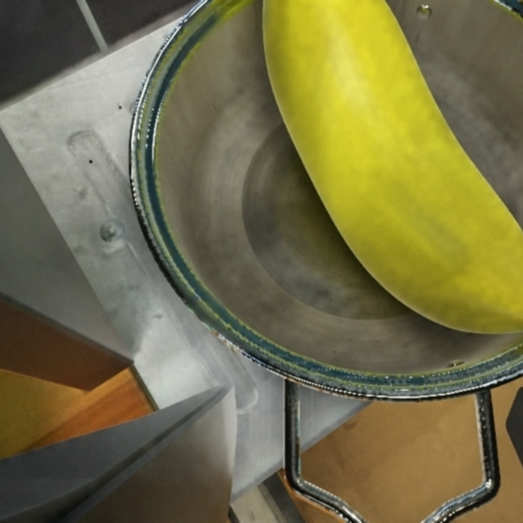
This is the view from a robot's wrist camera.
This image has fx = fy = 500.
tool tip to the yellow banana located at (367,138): 51 millimeters.
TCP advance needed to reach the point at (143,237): 43 millimeters.
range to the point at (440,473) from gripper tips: 123 millimeters.
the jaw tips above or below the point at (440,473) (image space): Above.
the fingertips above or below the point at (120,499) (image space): Above.
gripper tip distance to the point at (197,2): 119 millimeters.
